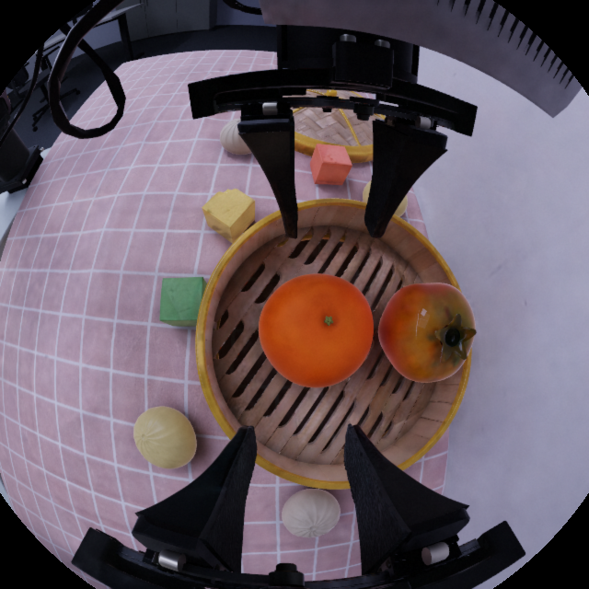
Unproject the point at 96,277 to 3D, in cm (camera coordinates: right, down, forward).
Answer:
(-19.9, -1.7, 18.9)

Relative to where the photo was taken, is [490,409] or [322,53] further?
[490,409]

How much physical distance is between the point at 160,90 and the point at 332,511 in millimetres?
620

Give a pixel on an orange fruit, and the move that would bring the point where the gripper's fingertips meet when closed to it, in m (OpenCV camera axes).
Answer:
(309,326), offset (0.005, -0.052, 0.025)

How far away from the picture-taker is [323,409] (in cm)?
17.5

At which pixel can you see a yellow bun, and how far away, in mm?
(175, 434), 144 mm

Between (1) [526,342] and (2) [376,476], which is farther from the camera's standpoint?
(1) [526,342]

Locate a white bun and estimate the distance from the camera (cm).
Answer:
[316,515], 13.9 cm

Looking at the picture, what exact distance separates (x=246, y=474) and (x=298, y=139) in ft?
1.056

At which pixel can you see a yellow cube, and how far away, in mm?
[229, 223], 193 mm

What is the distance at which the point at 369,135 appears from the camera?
0.921 ft

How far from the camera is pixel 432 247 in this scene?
18.8cm

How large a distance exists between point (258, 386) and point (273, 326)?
64 mm

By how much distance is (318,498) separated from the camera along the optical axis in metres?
0.153

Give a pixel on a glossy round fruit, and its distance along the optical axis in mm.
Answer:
(422,323), 134 mm

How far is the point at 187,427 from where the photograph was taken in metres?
0.156

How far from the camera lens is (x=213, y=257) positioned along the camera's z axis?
22.0 centimetres

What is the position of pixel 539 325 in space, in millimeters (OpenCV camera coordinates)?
(198, 25, 125)

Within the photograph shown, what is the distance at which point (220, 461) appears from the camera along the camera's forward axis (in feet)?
0.241

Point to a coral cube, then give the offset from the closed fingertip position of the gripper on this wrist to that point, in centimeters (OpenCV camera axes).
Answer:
[329,157], offset (3.6, -21.8, 12.9)

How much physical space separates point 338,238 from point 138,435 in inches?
9.34

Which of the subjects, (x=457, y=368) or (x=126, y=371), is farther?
(x=126, y=371)

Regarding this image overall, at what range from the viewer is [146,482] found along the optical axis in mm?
150
